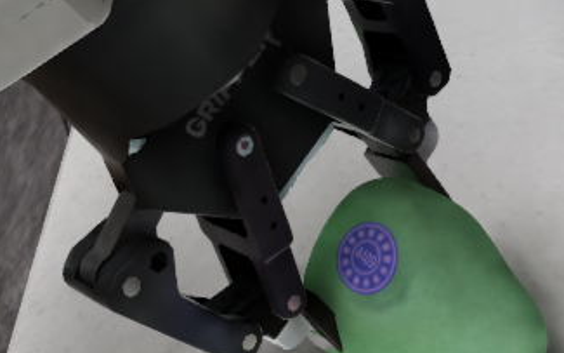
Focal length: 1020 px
which one is more distant the surface at (321,6) or the surface at (342,56)
surface at (342,56)
how far is it the surface at (200,4) to the surface at (342,56)
(in centimeters)
25.7
Does the green pear plush toy located at (372,263) lie beyond 70cm of the camera? Answer yes or no.
No
The surface at (193,96) vs the surface at (26,228), which is nearer the lens?
surface at (193,96)
